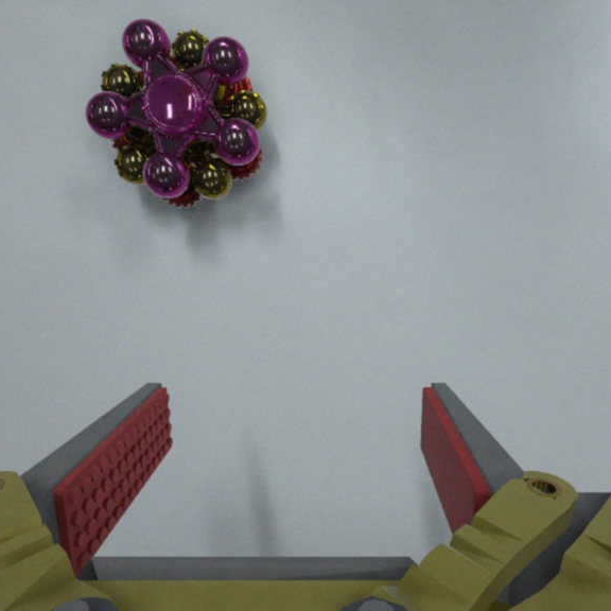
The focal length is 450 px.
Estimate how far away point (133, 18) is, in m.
0.22
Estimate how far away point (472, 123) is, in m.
0.23
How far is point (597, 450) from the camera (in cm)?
25.2
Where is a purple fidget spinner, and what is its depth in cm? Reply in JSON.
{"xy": [187, 110], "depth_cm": 18.8}
